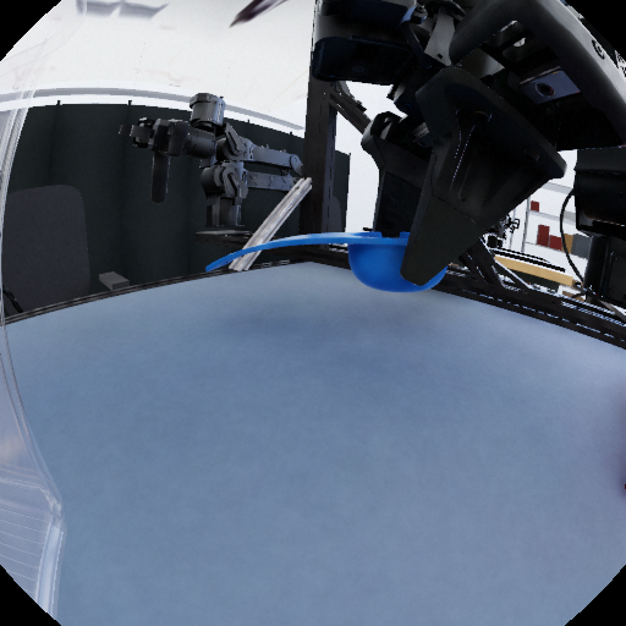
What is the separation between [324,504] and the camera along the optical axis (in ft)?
0.18

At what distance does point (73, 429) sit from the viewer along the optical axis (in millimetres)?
60

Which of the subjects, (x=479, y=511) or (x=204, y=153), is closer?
(x=479, y=511)

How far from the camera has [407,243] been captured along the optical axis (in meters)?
0.10

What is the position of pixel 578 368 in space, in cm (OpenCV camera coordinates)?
(16.4, 3.4, 11.1)

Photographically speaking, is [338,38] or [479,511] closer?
[479,511]

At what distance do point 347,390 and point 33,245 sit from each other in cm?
135.8

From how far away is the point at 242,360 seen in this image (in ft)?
0.38

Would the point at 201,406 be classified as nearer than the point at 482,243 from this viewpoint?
Yes

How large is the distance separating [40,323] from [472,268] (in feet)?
1.18

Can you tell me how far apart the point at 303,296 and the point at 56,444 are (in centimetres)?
18.2

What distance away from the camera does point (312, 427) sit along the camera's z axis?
8.1 centimetres

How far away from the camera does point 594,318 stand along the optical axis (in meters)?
0.15

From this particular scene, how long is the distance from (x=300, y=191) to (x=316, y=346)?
25.1 centimetres

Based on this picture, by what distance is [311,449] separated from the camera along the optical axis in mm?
72

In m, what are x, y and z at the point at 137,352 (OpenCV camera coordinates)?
(-0.083, 0.019, 0.112)

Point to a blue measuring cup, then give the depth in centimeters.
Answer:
(386, 254), 10.8 centimeters

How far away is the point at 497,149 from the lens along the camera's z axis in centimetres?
7.6
